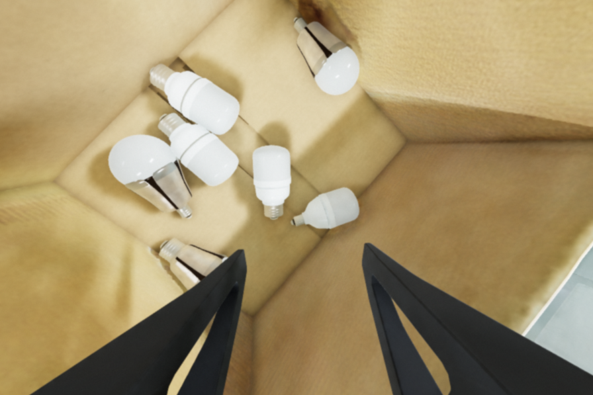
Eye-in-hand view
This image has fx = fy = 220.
Which one is the hand closer to, the cylindrical light bulb @ (213, 102) or the white light bulb @ (267, 167)? Answer in a sentence.
Comparing the cylindrical light bulb @ (213, 102) with the white light bulb @ (267, 167), the fingertips are nearer to the white light bulb.
Determine the displacement, expressed in the gripper frame, that brings the fingertips to the spot at (62, 329). A rough figure will do. Answer in a sentence.
Using the gripper's own axes, the move from the fingertips to the spot at (62, 329) is 18 cm to the left, 8 cm down and 2 cm forward.
How far away along the pointing direction is the globe bulb @ (324, 59) from the gripper fingertips? A rough figure will do. Answer in a sentence.
The gripper's remaining advance to be level with the globe bulb @ (324, 59) is 21 cm.
